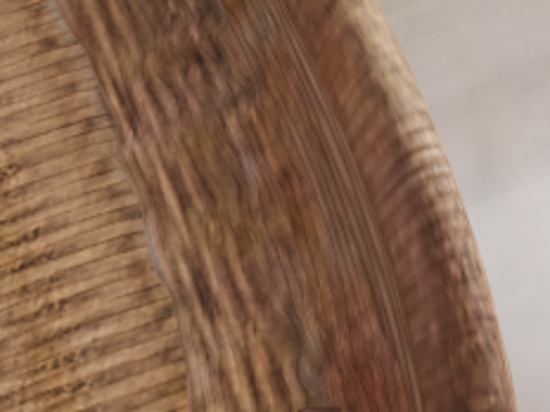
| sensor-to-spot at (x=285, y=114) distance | 0.25 m |
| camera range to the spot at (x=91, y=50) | 0.28 m |
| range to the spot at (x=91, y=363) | 0.26 m |
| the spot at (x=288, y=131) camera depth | 0.25 m |
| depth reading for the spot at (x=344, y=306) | 0.24 m |
